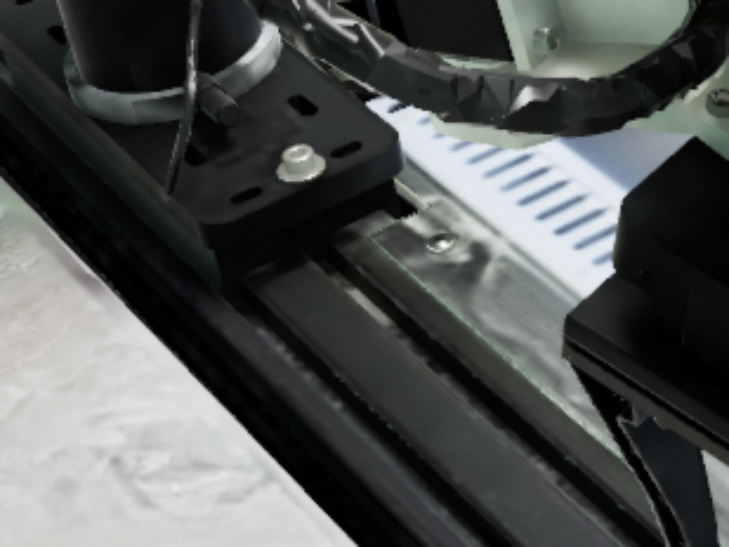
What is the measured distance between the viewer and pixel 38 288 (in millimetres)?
833

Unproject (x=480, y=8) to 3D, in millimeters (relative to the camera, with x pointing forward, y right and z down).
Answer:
(505, 22, -51)

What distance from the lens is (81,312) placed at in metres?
0.816

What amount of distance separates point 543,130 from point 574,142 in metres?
0.396

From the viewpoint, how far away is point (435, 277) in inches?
30.92

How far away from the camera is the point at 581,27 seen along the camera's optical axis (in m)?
0.505

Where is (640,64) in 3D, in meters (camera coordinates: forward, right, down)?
(0.445, 0.047, -0.035)

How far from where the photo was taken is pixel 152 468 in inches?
29.24

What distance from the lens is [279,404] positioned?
75.6 centimetres

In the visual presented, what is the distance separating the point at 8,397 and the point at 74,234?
165mm

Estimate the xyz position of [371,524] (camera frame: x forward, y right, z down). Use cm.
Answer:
(73.0, 0.2, 7.0)

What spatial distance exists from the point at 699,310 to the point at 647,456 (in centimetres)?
4.5

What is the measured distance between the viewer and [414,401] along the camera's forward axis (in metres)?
0.740

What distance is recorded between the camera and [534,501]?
693 millimetres

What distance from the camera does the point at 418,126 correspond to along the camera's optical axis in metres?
0.859

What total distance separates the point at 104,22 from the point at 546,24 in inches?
13.76

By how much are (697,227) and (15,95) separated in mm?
519
